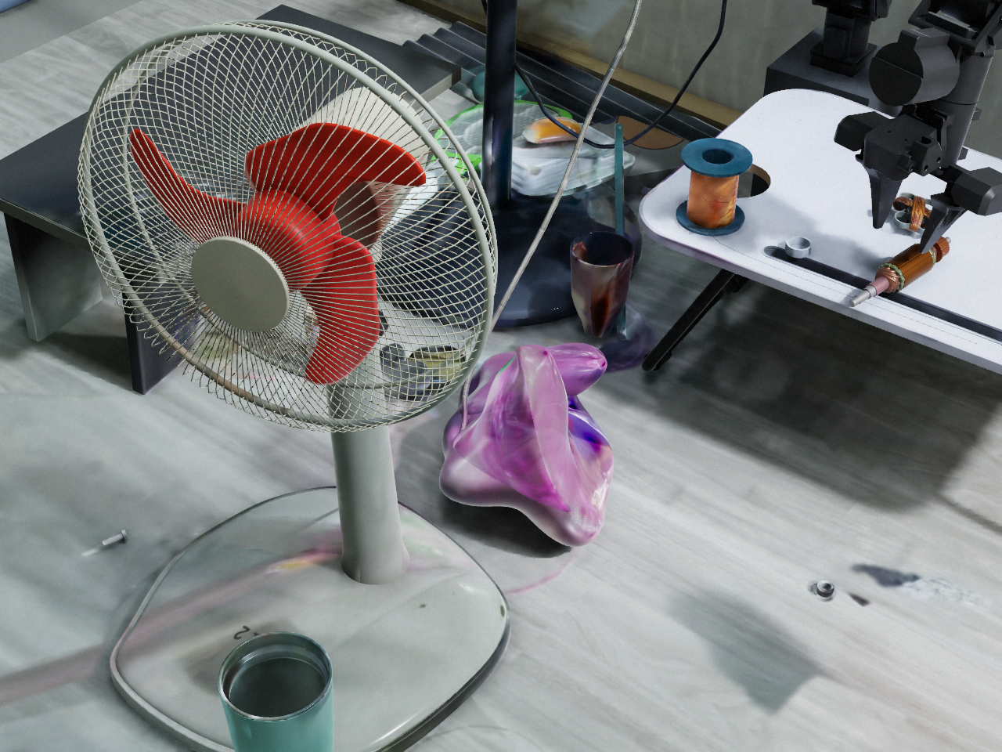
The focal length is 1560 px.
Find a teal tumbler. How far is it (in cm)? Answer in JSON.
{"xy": [266, 712], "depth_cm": 133.2}
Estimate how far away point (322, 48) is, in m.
2.026
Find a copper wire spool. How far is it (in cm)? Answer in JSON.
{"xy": [710, 175], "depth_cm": 160.6}
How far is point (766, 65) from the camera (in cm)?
227.3
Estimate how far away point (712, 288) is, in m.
1.728
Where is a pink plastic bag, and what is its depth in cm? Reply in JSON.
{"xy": [531, 457], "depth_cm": 150.2}
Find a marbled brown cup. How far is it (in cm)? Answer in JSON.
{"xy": [598, 267], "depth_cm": 184.2}
